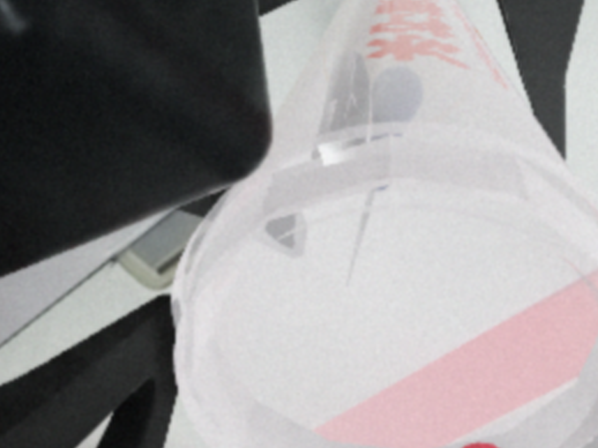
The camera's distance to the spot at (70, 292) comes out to 36.7 cm.
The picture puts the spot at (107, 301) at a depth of 36.7 cm.
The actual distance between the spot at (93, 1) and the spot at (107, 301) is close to 35.2 cm.
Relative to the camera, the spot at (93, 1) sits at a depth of 3.2 cm.
